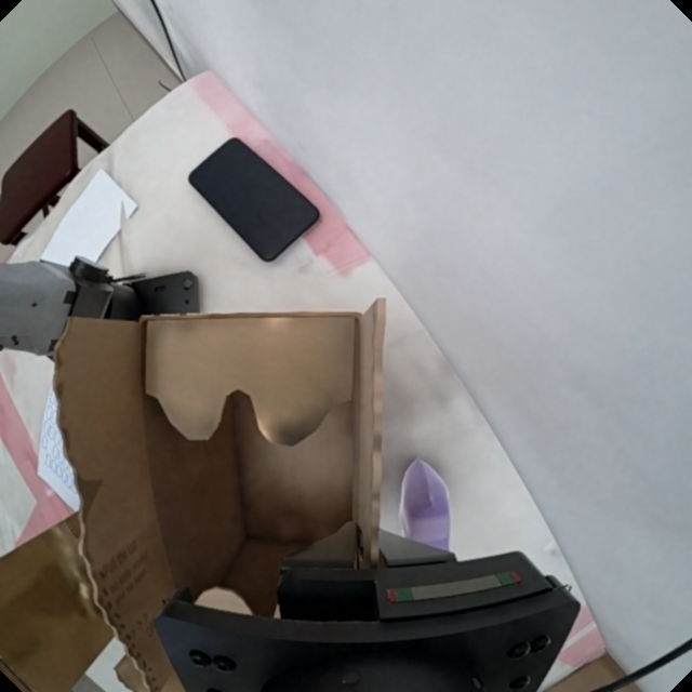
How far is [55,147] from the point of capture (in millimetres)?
494

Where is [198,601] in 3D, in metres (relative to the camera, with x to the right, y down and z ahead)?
(-0.085, 0.147, 0.134)

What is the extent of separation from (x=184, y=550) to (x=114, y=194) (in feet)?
1.405

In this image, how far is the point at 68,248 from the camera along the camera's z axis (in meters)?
0.329

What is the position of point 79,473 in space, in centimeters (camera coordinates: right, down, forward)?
(-9.8, 4.7, 8.6)

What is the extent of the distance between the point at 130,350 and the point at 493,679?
0.179m

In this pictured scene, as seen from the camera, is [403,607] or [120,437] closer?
[403,607]

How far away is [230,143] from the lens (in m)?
0.322

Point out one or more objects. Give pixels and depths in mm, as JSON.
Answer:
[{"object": "black phone", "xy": [263, 228], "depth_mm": 321}, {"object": "white paper sheet", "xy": [85, 237], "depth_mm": 329}, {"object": "purple white packet", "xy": [417, 497], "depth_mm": 240}]

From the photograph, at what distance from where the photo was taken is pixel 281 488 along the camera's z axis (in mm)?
270

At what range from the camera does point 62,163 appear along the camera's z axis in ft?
1.620

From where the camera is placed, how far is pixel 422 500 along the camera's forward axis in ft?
0.764

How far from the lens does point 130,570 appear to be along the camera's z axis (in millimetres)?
101

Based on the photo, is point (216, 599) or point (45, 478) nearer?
point (216, 599)

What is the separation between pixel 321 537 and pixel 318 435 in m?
0.104

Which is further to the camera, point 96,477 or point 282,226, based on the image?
point 282,226

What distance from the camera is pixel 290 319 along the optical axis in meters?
0.138

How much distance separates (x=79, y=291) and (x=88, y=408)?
147mm
